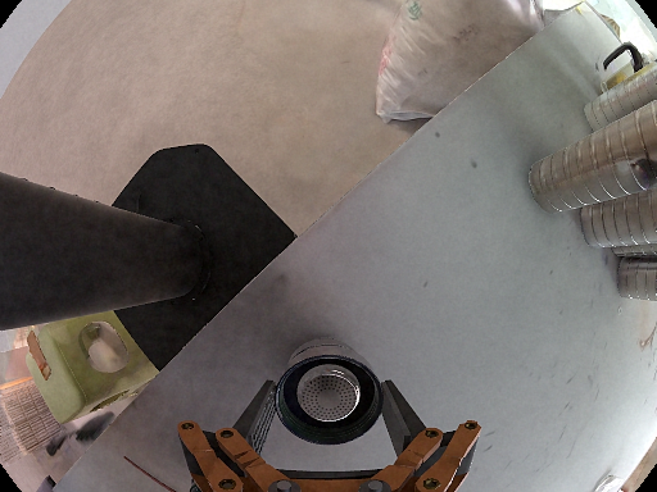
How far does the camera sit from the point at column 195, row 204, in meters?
0.535 m
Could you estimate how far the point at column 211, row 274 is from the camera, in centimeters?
52.6 cm
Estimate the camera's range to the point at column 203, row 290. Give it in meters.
0.523 m
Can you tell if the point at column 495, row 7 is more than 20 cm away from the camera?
yes
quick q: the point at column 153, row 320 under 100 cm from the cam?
yes
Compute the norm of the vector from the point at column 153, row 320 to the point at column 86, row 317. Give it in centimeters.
38.9 cm
